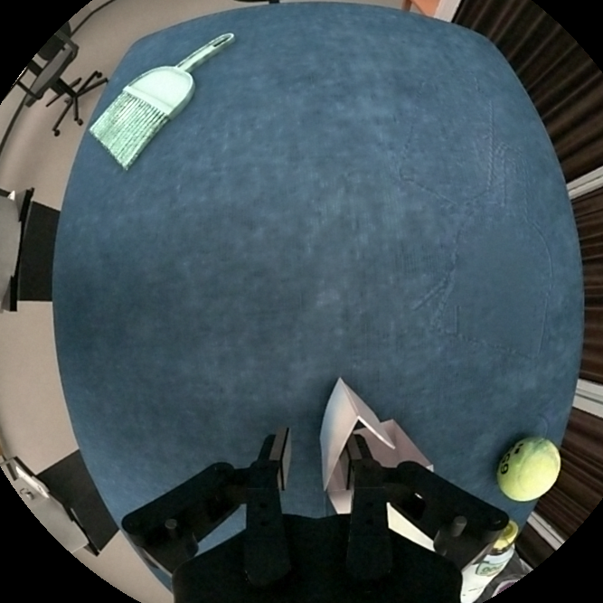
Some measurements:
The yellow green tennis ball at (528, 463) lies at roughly 11.5 cm from the camera.
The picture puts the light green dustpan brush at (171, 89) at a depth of 16.1 cm.
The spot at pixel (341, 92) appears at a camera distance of 16.0 cm.
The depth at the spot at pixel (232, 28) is 16.4 cm.
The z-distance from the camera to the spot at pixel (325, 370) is 16.4 cm.
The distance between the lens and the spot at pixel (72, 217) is 17.2 cm.
